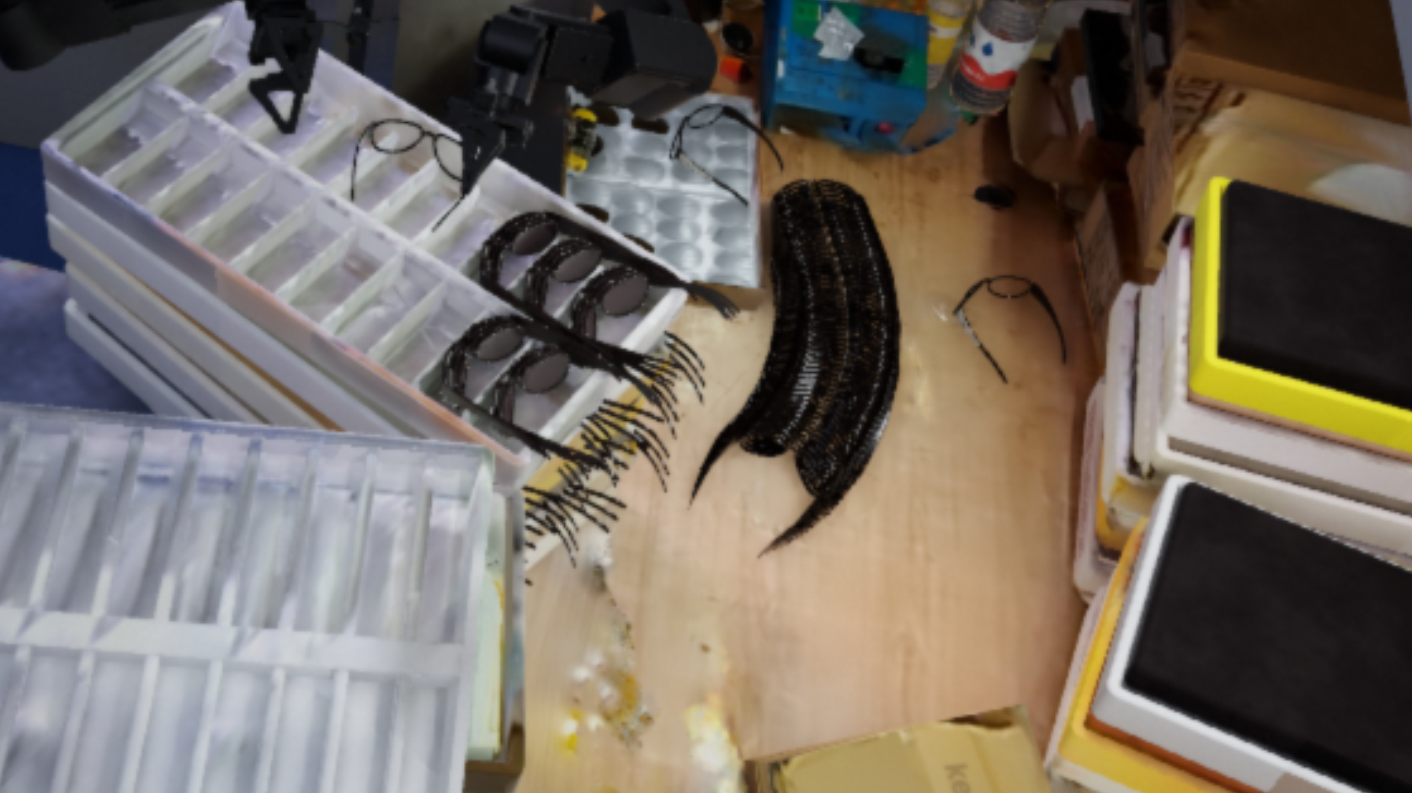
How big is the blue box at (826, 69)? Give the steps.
Real size ~ 25.4 cm
Endpoints: (760, 61), (926, 83)
Size in pixels = sqrt((926 - 760)**2 + (83 - 61)**2) = 167 px
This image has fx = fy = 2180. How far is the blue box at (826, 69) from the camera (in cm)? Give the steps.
Distance = focal length * real size / size in pixels = 2180 * 25.4 / 167 = 331.6 cm
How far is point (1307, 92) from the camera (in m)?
3.061
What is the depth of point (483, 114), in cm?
245.2
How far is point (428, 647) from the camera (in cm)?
214.3
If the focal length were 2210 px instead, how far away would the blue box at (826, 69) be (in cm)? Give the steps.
Distance = focal length * real size / size in pixels = 2210 * 25.4 / 167 = 336.1 cm
